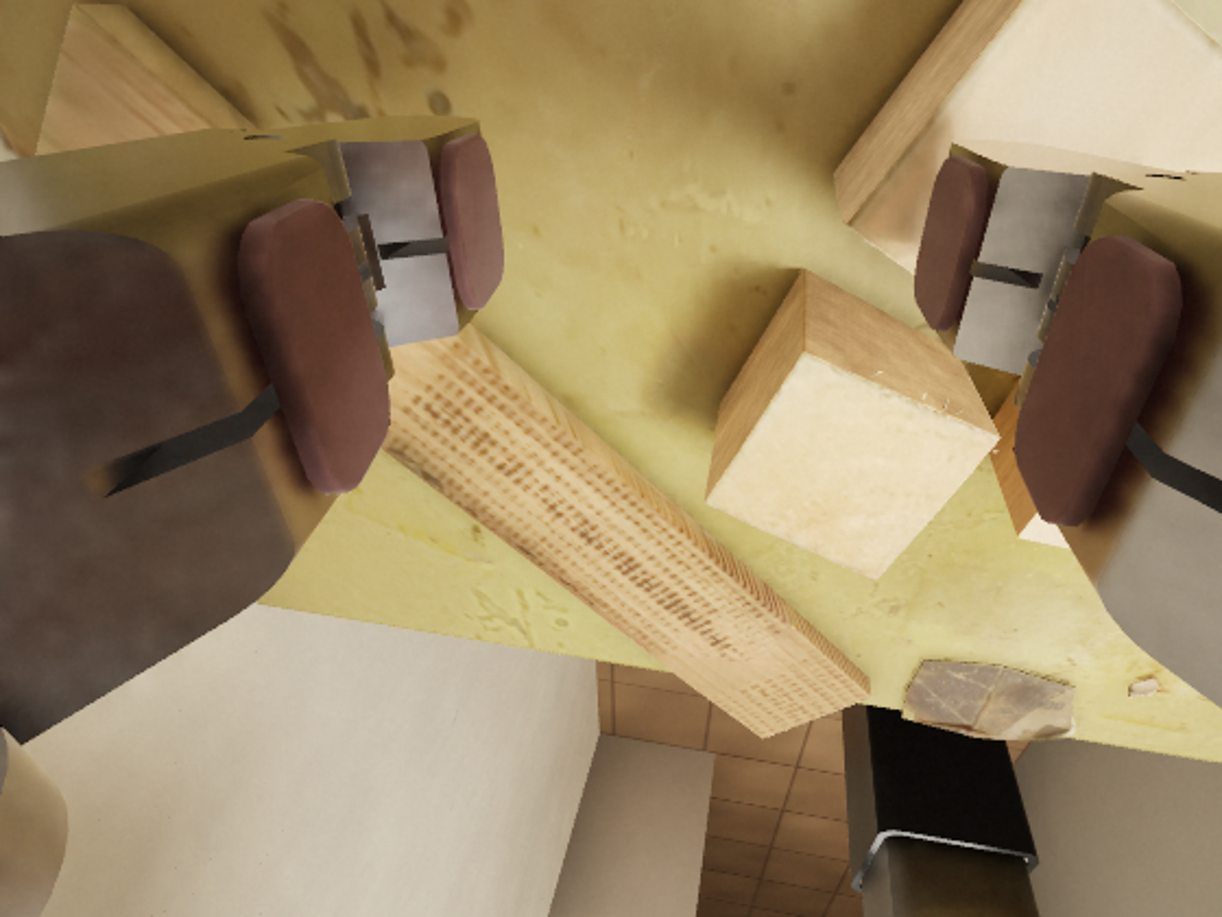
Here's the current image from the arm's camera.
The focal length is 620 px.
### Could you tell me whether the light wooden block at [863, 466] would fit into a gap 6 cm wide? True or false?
false

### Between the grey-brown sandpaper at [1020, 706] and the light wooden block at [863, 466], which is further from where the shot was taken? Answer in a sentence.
Ranking the light wooden block at [863, 466] and the grey-brown sandpaper at [1020, 706] by depth, the farther comes out as the grey-brown sandpaper.

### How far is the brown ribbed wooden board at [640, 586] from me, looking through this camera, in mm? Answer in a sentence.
Looking through the camera, the brown ribbed wooden board at [640, 586] is about 365 mm away.

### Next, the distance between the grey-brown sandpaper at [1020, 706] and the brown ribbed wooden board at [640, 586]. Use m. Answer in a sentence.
The brown ribbed wooden board at [640, 586] lies at a distance from the grey-brown sandpaper at [1020, 706] of about 0.260 m.

